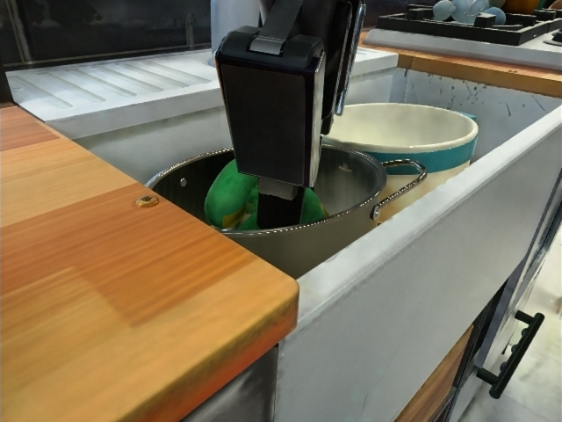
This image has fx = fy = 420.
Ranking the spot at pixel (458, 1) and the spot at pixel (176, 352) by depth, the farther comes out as the spot at pixel (458, 1).
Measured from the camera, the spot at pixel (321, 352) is one hundred twenty-eight millimetres away.
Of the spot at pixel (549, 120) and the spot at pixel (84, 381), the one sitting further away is the spot at pixel (549, 120).
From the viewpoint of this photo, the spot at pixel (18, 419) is sixty-eight millimetres away.
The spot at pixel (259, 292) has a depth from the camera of ninety-seven millimetres.
